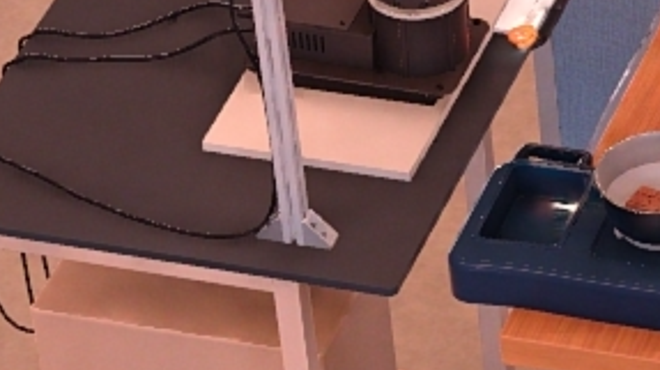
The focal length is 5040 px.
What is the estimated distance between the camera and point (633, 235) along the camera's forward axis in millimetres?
4362

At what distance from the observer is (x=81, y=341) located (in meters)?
4.79

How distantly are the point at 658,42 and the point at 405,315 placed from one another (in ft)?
3.04

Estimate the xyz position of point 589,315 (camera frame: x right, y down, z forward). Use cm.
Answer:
(22.6, 11.4, 437.3)

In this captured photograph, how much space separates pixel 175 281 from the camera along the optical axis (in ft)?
15.75

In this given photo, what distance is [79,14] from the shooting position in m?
4.82

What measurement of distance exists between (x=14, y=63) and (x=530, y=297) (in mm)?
643

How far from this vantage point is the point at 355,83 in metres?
4.65

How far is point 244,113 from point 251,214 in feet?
0.46

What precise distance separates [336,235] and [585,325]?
26.7 cm

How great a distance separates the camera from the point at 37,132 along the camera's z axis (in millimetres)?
4682

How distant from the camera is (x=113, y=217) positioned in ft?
14.99

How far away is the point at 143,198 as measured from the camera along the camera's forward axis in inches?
180.57

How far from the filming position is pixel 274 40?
14.342 feet

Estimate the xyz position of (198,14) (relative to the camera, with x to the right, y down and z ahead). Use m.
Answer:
(-0.125, -0.162, 4.805)

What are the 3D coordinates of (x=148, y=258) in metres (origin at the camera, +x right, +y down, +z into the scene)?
(-0.163, 0.066, 4.533)

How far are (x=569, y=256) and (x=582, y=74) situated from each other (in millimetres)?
799
